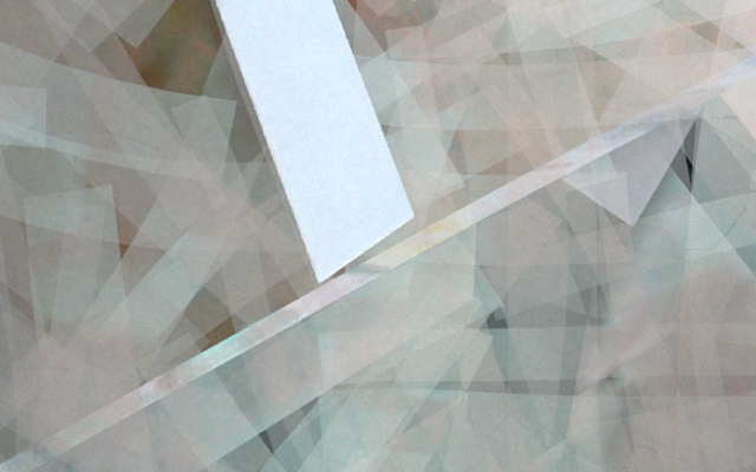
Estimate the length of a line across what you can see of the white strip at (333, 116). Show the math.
Physical size ≈ 3.2 cm
Opposite edges: (267, 141), (371, 103)
Size in pixels = √((371 − 267)² + (141 − 103)²) = 111 px
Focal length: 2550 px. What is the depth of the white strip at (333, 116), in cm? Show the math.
Depth = focal length × physical size ÷ size in pixels = 2550 × 3.2 ÷ 111 = 73.5 cm
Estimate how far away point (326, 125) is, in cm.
72.7
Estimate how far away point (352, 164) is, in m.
0.722
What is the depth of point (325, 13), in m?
0.740
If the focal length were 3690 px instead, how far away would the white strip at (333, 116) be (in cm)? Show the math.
Depth = focal length × physical size ÷ size in pixels = 3690 × 3.2 ÷ 111 = 106.4 cm
